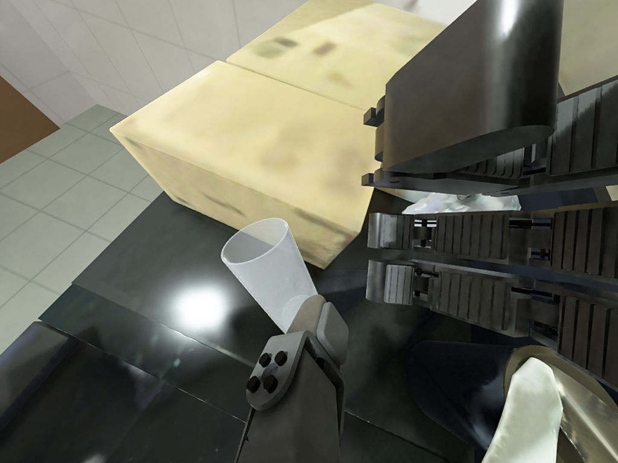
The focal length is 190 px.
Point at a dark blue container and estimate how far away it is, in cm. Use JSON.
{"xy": [472, 410], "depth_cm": 16.2}
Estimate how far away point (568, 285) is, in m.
0.074
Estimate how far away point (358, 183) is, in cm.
21.5
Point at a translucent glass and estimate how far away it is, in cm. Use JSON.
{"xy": [279, 258], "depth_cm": 16.3}
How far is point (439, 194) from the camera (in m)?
0.321
